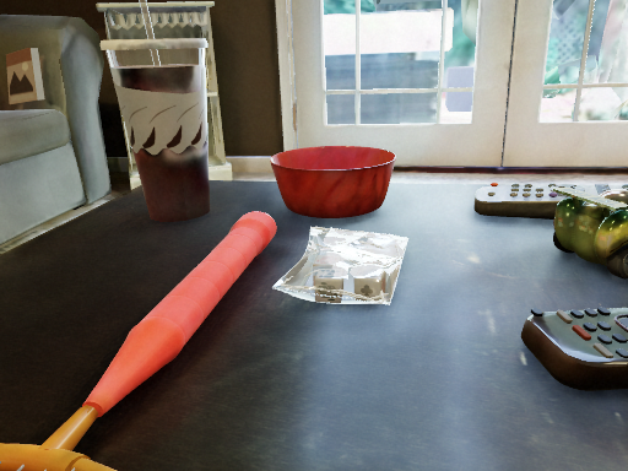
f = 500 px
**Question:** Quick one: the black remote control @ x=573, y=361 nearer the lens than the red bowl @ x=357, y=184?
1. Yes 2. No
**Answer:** 1

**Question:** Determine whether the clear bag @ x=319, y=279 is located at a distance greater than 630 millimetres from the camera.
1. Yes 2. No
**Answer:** 2

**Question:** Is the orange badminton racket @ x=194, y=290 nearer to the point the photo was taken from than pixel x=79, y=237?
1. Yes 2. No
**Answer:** 1

